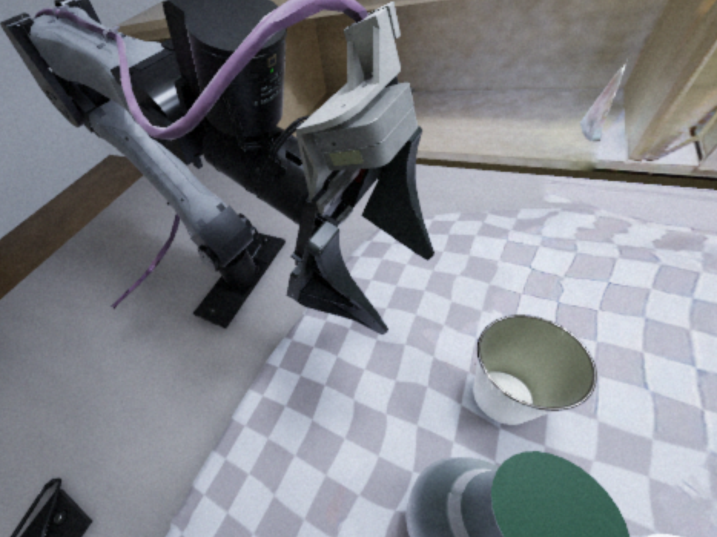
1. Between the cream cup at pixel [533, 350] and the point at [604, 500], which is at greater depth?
The cream cup at pixel [533, 350]
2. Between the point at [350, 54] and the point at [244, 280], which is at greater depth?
The point at [244, 280]
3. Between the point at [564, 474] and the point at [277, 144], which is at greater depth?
The point at [277, 144]
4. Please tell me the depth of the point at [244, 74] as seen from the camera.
Approximately 17.3 centimetres
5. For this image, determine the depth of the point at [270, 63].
Approximately 17.7 centimetres
